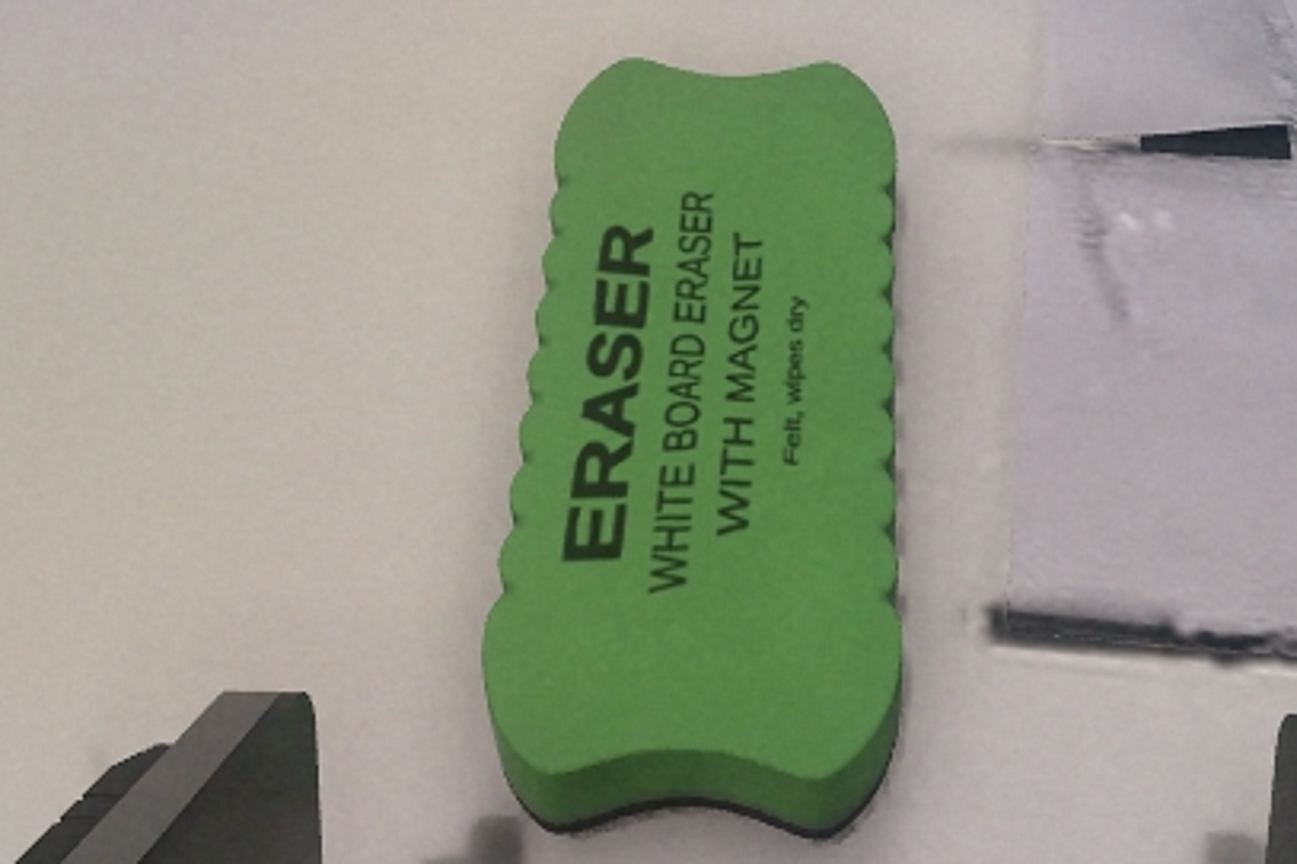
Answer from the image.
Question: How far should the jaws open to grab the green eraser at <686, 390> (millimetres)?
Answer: roughly 51 mm

